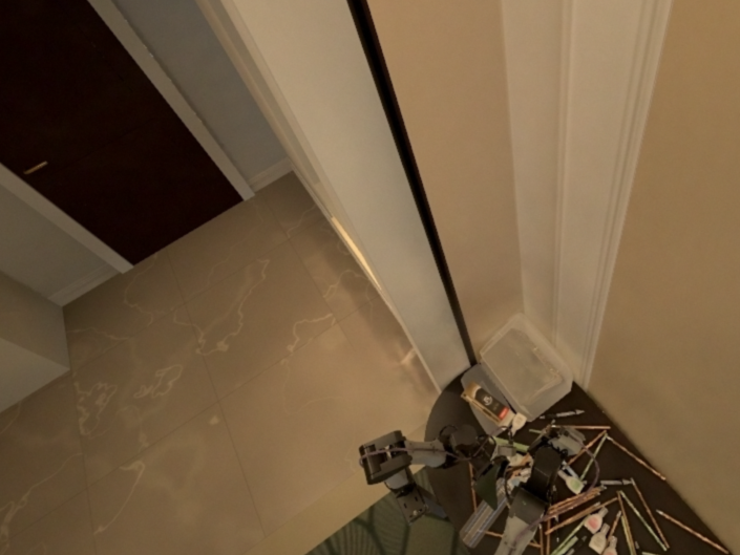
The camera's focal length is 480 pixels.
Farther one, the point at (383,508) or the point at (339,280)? The point at (339,280), it's more distant.
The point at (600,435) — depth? Maybe 4.8 feet.
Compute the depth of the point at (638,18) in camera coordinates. It's about 1.7 feet away.
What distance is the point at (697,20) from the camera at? 1.6 feet or so.
